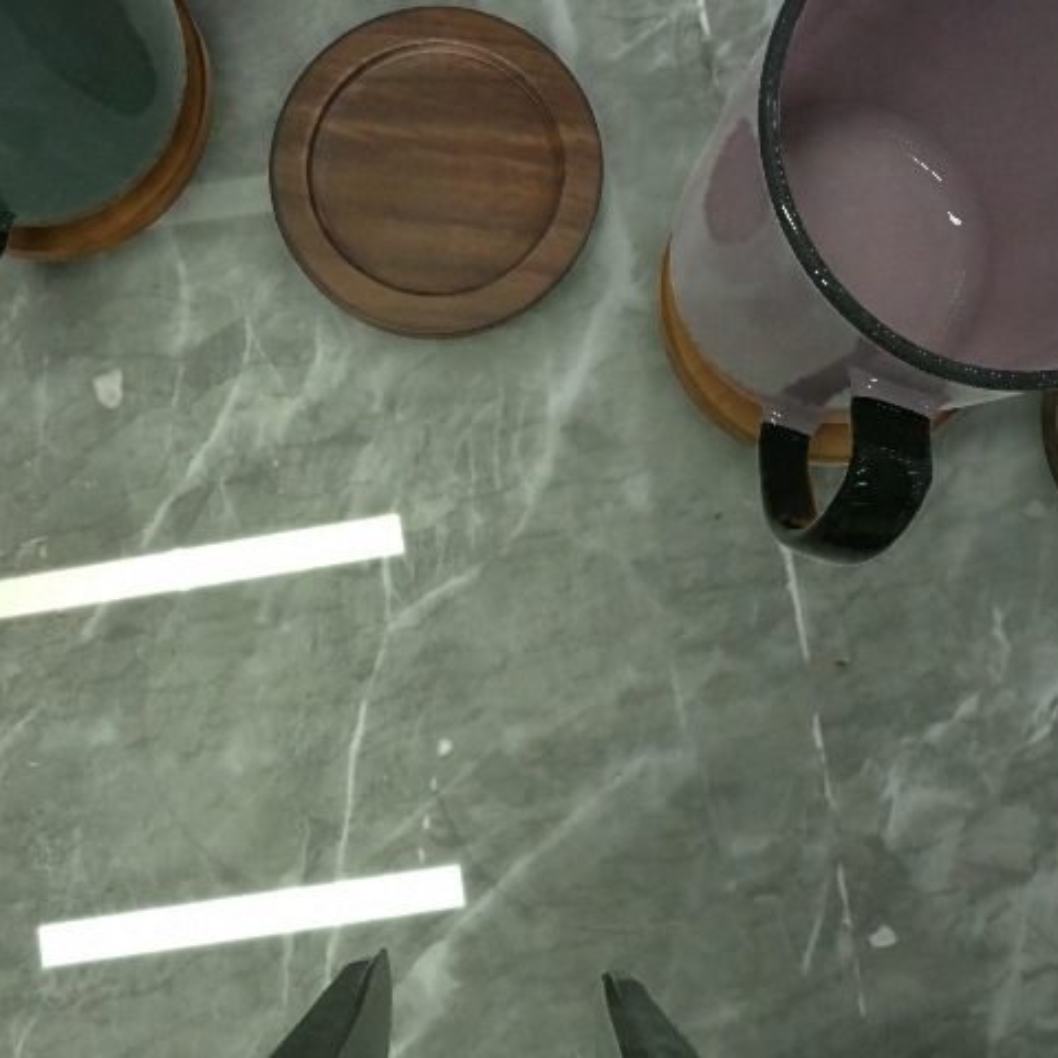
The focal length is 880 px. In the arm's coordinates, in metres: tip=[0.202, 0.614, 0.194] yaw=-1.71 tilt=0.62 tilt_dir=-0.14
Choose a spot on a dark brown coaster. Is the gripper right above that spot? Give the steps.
Dark brown coaster: at (444, 217)
Where the gripper would land: (484, 743)
Offset right in the picture ≈ -0.011 m
Offset up in the picture ≈ 0.143 m
Picture right, in the arm's axes = (cos(yaw), sin(yaw)) = (cos(-1.71), sin(-1.71)) = (-0.139, -0.990)
Picture up, in the arm's axes = (-sin(yaw), cos(yaw)) = (0.990, -0.139)
Move = offset right · picture right + offset up · picture up = -0.011 · (-0.139, -0.990) + 0.143 · (0.990, -0.139) = (0.143, -0.009) m
Goal = tip + move = (0.202, 0.614) + (0.143, -0.009) = (0.345, 0.605) m
Distance to move = √(0.143² + (-0.009)²) = 0.143 m
Lined up (within 0.02 m)? 0.143 ≥ 0.02, so no
